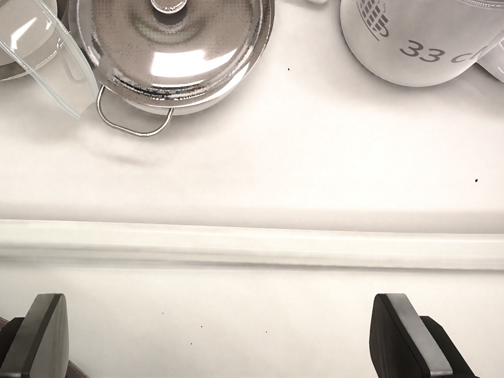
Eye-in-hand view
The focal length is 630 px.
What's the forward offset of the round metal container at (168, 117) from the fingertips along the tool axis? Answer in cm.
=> 13
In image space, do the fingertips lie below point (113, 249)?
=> yep
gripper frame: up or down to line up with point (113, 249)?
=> down
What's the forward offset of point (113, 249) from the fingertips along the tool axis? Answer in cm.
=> 11
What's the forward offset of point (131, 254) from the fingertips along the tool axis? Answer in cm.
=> 12
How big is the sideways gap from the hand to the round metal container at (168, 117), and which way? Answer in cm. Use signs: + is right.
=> -2
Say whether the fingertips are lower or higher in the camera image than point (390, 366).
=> higher
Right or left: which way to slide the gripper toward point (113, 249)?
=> left
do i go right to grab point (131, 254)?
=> nope
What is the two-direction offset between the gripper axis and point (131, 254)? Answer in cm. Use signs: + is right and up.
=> [-4, -4]
